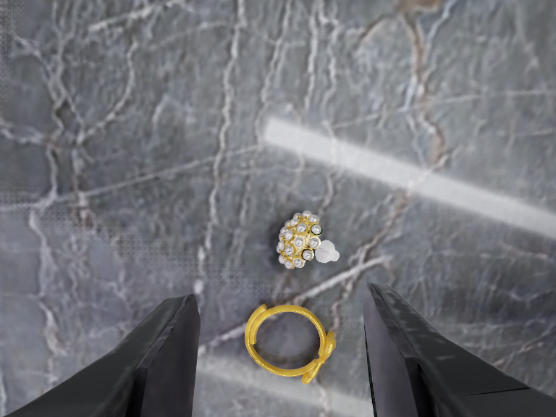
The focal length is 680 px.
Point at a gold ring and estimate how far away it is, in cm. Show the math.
Pixel: (313, 370)
Edge pixels: (251, 315), (322, 364)
Apparent size = √((322 - 251)² + (364 - 315)²) = 86 px
Real size ≈ 2.3 cm
Distance from the camera = focal length · real size / apparent size = 680 · 2.3 / 86 = 18.2 cm
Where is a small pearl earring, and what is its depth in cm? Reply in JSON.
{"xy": [299, 231], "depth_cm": 16.5}
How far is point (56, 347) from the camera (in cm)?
19.0
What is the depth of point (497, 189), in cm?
17.0
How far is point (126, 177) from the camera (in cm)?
17.2
